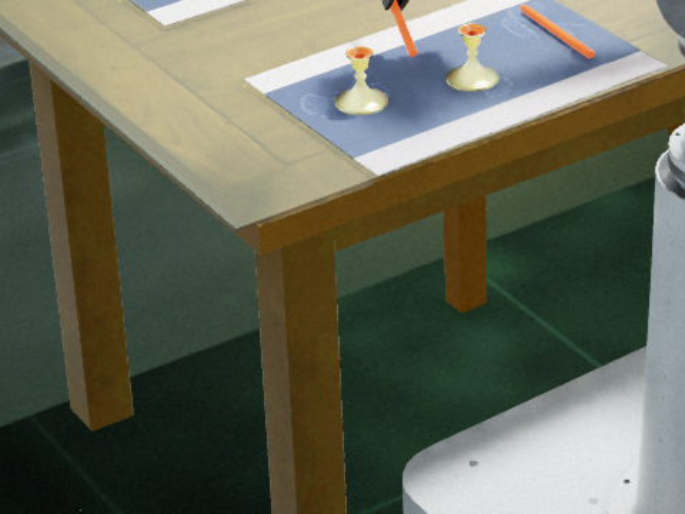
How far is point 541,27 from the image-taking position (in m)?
3.194

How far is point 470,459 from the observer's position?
3.122 metres

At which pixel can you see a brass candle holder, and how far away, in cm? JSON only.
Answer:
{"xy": [348, 103], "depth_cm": 302.5}

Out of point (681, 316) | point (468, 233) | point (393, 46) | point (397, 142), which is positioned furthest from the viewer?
point (468, 233)

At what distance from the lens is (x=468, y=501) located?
120.03 inches

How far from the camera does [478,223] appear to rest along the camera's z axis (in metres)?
3.897

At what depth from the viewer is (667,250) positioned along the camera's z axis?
2747 millimetres

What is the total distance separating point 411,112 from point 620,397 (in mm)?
506

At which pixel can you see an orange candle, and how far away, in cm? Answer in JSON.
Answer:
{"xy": [582, 50], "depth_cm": 311.8}

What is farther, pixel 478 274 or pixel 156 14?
pixel 478 274

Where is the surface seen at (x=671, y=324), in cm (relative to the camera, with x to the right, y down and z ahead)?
(37.8, 7.8, 278.8)

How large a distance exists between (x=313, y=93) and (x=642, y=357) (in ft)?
1.991

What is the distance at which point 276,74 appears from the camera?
311.1 centimetres

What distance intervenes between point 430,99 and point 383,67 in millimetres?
104

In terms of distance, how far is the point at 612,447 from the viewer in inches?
123.28

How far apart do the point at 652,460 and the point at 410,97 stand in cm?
54.6

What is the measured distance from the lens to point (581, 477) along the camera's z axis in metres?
3.081

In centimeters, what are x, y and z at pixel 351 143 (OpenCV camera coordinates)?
(1.1, -13.8, 295.7)
